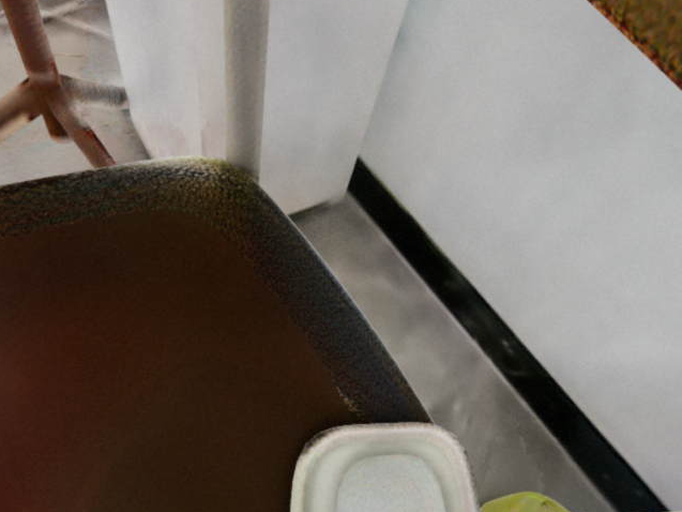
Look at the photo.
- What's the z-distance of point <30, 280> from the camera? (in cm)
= 28.5
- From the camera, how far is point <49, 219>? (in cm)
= 30.8
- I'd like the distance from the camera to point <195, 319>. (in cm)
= 29.0
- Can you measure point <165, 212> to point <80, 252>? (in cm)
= 5.4
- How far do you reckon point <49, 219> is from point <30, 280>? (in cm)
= 4.3
